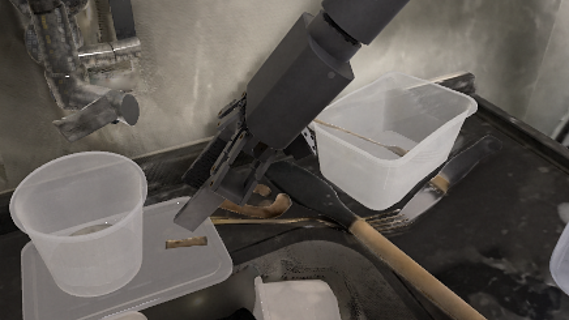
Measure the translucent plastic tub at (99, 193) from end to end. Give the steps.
True size ~ 12.7 cm
Edges: (53, 160), (133, 276)
Size in pixels = sqrt((133 - 53)**2 + (276 - 160)**2) = 141 px
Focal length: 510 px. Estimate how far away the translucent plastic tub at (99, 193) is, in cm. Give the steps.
Depth = focal length * true size / size in pixels = 510 * 12.7 / 141 = 45.9 cm
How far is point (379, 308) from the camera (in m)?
0.52
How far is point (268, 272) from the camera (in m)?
0.54
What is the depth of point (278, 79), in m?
0.38
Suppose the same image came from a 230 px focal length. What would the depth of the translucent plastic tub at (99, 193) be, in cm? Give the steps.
Depth = focal length * true size / size in pixels = 230 * 12.7 / 141 = 20.7 cm
